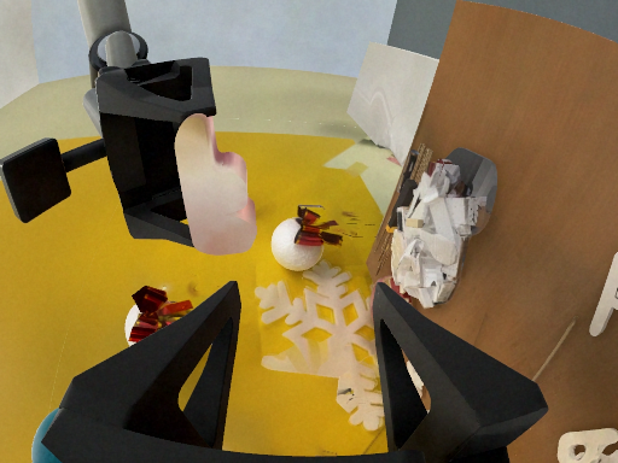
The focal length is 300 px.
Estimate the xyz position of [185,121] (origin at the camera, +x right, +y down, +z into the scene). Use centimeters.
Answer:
(-4.3, -3.9, 9.5)

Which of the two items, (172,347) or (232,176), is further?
(232,176)

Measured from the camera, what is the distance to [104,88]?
114mm

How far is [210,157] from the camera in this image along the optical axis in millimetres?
105

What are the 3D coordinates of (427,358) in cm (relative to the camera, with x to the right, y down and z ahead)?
(2.8, 3.0, 6.3)

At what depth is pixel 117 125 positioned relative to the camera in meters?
0.140

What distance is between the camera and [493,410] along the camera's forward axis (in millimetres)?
41

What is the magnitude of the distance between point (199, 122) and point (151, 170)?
11.4cm

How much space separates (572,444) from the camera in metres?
0.126

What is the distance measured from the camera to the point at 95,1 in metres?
0.207

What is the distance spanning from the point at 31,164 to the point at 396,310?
203 mm

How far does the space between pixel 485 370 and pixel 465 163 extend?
29.9 centimetres

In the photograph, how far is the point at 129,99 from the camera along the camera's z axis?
10.8 cm

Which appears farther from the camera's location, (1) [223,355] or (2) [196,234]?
(2) [196,234]

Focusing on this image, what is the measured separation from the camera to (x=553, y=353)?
0.580 feet

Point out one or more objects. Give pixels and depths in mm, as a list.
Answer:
- white foam ball [293, 241]: 517 mm
- white scrap [421, 209]: 347 mm
- grey container [474, 177]: 284 mm

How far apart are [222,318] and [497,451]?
90mm

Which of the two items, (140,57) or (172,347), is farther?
(140,57)
